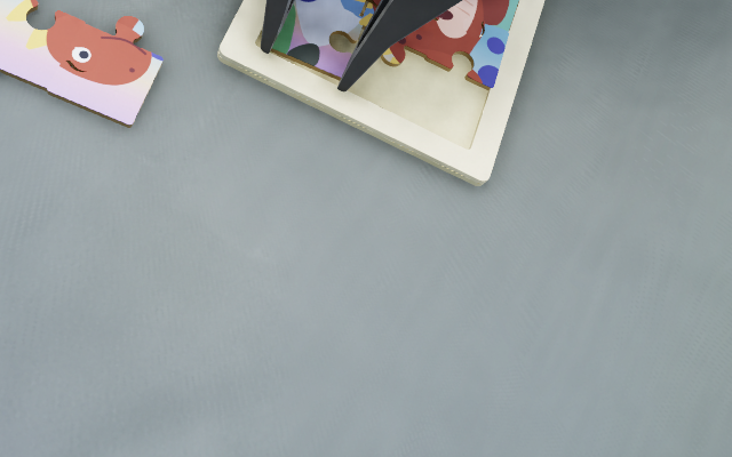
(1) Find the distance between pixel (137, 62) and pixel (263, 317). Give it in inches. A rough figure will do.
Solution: 4
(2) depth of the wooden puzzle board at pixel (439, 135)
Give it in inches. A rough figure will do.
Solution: 14
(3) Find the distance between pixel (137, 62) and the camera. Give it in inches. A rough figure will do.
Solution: 12
